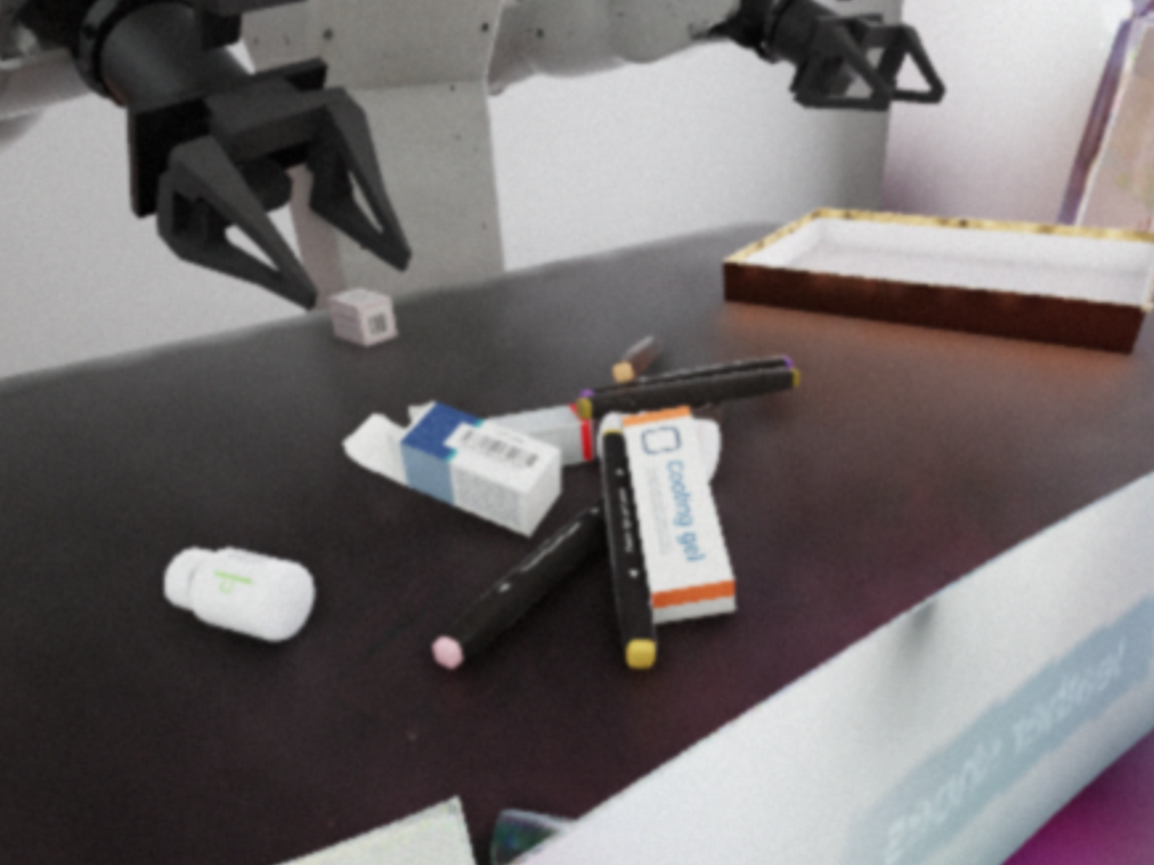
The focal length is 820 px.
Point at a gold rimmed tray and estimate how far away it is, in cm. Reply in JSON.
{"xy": [890, 274], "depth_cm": 78.8}
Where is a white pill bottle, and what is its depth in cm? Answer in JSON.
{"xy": [240, 593], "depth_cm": 33.3}
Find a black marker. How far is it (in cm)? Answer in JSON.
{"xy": [638, 651], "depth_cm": 31.7}
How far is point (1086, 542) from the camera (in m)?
0.227
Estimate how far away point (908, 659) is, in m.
0.189
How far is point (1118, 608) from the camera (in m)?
0.247
